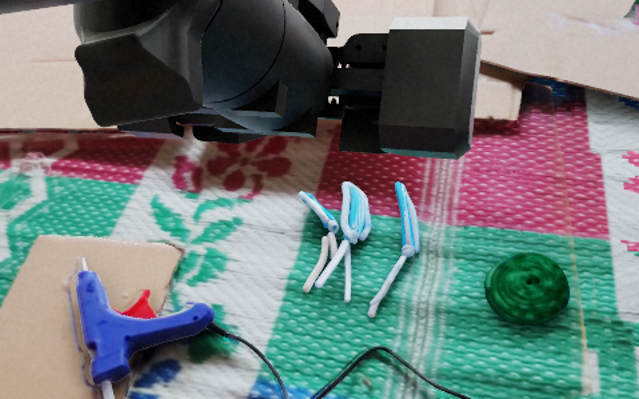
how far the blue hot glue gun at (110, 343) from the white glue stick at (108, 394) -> roughly 4.1 centimetres
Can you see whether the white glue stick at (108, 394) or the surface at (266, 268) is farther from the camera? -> The surface at (266, 268) is the more distant one.
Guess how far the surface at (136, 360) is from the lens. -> Maybe 51.1 centimetres.
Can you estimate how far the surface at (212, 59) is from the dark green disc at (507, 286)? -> I get 37.3 centimetres.
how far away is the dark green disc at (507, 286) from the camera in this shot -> Estimated at 49.3 centimetres.
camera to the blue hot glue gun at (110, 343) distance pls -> That's 50.0 centimetres.
